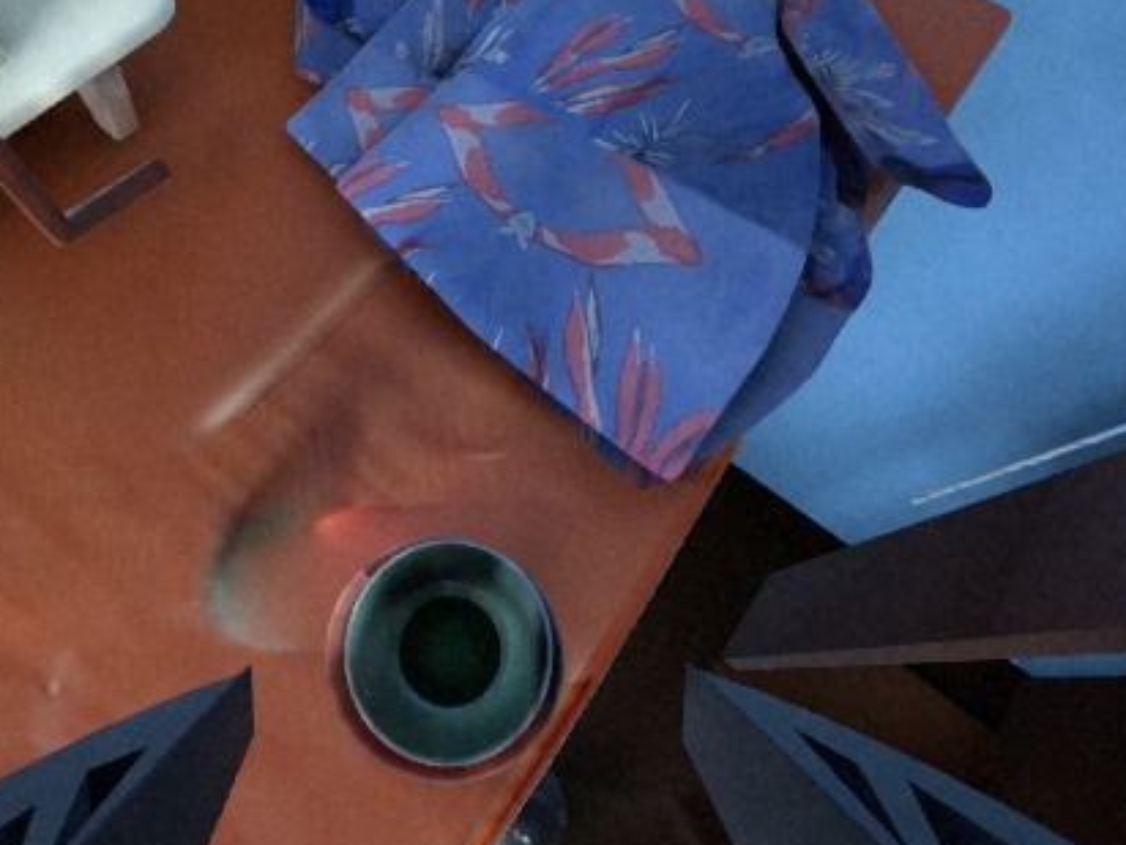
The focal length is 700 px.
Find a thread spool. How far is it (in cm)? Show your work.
Pixel: (438, 616)
Edge pixels: (358, 574), (530, 746)
Apparent size = √((530 - 358)² + (746 - 574)²) = 243 px
Real size ≈ 2.8 cm
Distance = focal length · real size / apparent size = 700 · 2.8 / 243 = 8.1 cm
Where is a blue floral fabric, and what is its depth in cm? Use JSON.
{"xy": [706, 258], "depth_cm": 21.6}
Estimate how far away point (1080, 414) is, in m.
0.518
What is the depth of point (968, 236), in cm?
47.7
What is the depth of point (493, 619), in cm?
8.4
